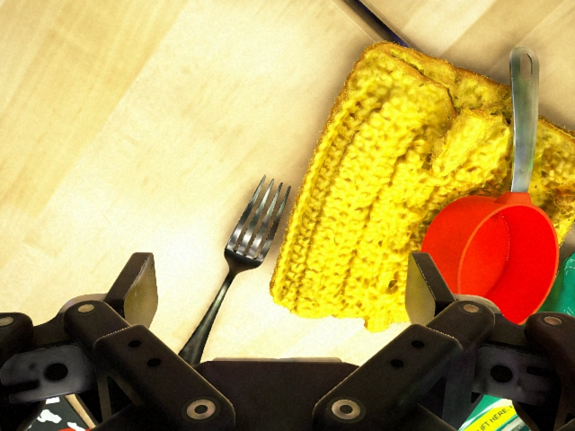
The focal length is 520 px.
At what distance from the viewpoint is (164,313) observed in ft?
1.327

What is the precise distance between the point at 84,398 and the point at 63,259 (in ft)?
0.895

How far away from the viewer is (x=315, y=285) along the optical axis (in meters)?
0.313

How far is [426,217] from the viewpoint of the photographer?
29.8 cm

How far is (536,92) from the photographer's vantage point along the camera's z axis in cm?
27.1

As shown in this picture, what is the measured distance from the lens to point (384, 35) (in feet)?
0.971

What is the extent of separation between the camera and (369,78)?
0.839 feet

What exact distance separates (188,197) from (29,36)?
131 mm

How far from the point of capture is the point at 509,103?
28.4cm

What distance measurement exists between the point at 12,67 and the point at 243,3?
0.145 meters

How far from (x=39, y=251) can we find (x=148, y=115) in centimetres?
14.6

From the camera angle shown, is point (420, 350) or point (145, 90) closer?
point (420, 350)

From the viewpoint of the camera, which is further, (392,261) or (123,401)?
(392,261)

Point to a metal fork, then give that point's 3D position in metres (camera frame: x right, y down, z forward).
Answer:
[243,260], at (-0.030, 0.031, 0.349)

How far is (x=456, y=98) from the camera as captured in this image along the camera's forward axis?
0.270m

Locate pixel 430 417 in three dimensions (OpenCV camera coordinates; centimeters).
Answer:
(2.8, 3.9, 10.0)

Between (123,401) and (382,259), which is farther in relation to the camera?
(382,259)

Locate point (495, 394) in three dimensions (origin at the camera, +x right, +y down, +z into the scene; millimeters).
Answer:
(53, 46, 132)

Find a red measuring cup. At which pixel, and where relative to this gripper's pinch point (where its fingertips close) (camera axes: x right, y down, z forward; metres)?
(502, 246), offset (0.134, 0.002, 0.124)
